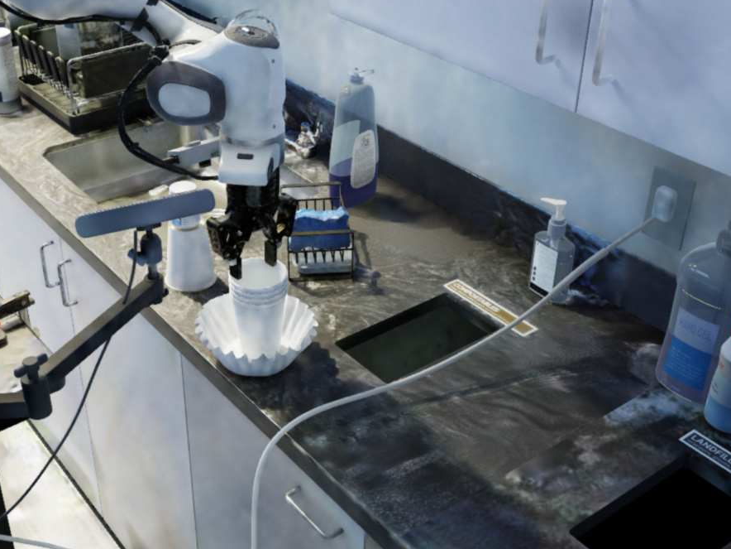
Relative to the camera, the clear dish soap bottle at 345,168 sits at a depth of 1.82 metres.
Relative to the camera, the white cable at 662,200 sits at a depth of 1.48 metres.
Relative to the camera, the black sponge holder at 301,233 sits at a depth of 1.61 metres.
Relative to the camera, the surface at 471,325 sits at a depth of 1.78 metres.
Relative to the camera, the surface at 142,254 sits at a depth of 1.23 metres.
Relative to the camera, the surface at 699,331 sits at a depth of 1.37 metres.
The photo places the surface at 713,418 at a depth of 1.37 metres.
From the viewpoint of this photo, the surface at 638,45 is 1.04 metres away.
